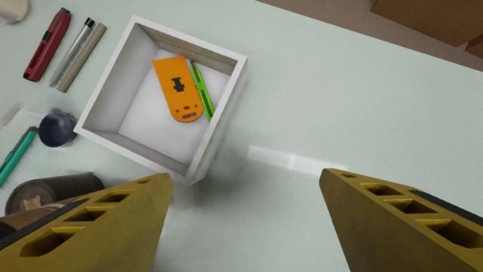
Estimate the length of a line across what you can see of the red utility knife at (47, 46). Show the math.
Physical size: about 13.6 cm
Edge pixels: (30, 80), (67, 9)
Size in the image = sqrt((67 - 30)^2 + (80 - 9)^2) = 80 px
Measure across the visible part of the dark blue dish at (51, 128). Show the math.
Physical size: about 5.5 cm
Edge pixels: (56, 111), (58, 146)
Size in the image = sqrt((58 - 56)^2 + (146 - 111)^2) = 35 px
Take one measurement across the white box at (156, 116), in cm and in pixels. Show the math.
Physical size: about 16.3 cm
Edge pixels: (135, 161), (194, 37)
Size in the image = sqrt((194 - 135)^2 + (161 - 37)^2) = 137 px
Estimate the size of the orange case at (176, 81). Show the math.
Physical size: about 10.2 cm
Edge pixels: (168, 58), (191, 122)
Size in the image = sqrt((191 - 168)^2 + (122 - 58)^2) = 68 px
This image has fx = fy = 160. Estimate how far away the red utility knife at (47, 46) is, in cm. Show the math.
Distance = focal length * physical size / size in the image = 160 * 13.6 / 80 = 27.2 cm
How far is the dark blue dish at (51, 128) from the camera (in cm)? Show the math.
Distance = focal length * physical size / size in the image = 160 * 5.5 / 35 = 25.1 cm
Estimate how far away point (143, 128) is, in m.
0.24
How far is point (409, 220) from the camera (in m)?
0.05
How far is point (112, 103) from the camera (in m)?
0.21
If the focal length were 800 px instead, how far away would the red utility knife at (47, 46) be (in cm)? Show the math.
Distance = focal length * physical size / size in the image = 800 * 13.6 / 80 = 136.0 cm
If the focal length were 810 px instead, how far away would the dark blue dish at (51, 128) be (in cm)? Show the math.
Distance = focal length * physical size / size in the image = 810 * 5.5 / 35 = 127.3 cm
